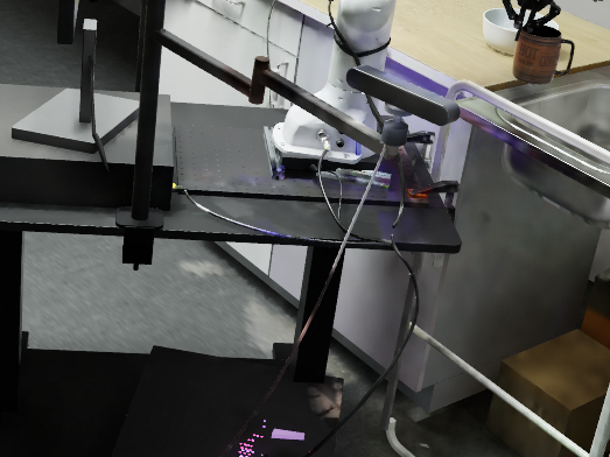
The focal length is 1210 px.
The distance from the camera to the brown mug at 545,47 comes out to 2.59 m.
The brown mug at 545,47 and pixel 270,75 sit about 0.93 m from each other.
The distance between the lens and pixel 420,233 is 2.37 m.
From the camera's viewpoint, the closer of pixel 355,6 and pixel 270,75 is pixel 270,75.
The distance from the camera to pixel 568,423 comes out to 2.90 m.
